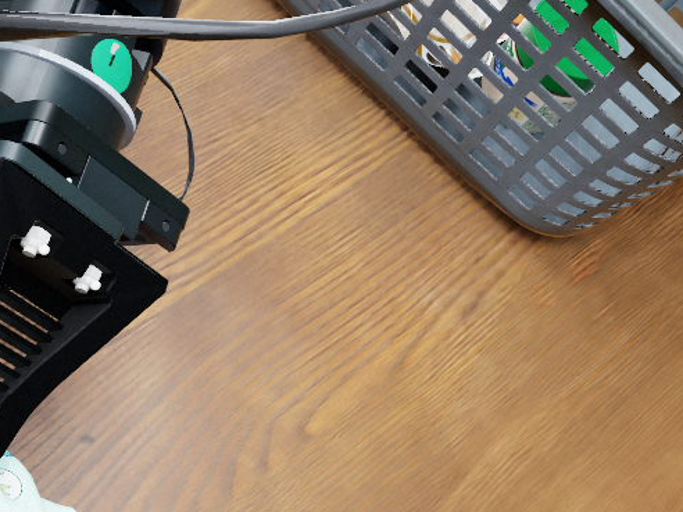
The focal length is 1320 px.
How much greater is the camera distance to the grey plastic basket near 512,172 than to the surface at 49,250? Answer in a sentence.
The offset in depth of the grey plastic basket near 512,172 relative to the surface at 49,250 is 20.7 in.
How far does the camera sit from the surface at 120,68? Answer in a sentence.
The range from the camera to the surface at 120,68 is 16.4 in.
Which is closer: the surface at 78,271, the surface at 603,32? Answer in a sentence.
Weighing the surface at 78,271 against the surface at 603,32 for camera distance, the nearer is the surface at 78,271.
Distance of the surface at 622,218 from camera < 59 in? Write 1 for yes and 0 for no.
1
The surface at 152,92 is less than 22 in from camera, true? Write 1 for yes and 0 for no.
0
